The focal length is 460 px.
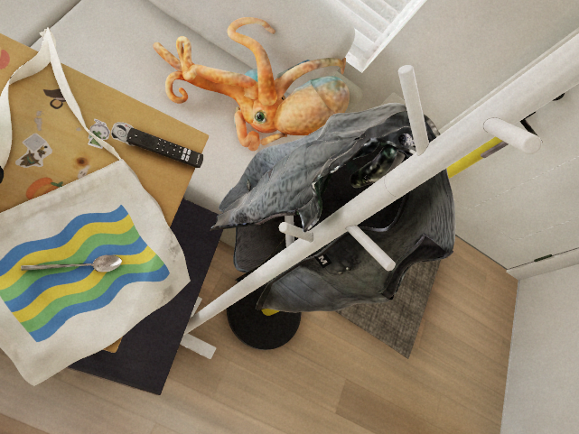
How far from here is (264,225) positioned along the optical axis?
1.281 m

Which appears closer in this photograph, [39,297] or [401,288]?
[39,297]

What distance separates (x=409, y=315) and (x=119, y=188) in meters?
1.732

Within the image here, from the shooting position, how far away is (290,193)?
2.662 ft

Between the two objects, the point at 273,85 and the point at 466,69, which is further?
the point at 466,69

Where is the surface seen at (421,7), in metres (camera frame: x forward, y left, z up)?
(1.598, -0.466, 0.739)

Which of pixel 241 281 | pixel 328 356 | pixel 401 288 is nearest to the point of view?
pixel 241 281

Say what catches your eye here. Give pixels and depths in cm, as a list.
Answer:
- silver spoon [103, 263]: 84.5 cm
- tote bag [91, 313]: 80.7 cm

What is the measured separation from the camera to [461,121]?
515mm

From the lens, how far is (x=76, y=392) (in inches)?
62.10

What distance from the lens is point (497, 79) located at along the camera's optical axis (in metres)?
1.705

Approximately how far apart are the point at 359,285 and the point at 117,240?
0.463 meters

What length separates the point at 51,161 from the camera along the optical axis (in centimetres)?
87.6

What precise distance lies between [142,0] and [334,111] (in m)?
0.847

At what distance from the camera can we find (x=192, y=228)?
1.501 metres

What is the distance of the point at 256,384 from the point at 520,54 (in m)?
1.593

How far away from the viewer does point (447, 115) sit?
1.929 meters

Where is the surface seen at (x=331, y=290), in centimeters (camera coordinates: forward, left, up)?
(90.7, -8.6, -14.7)
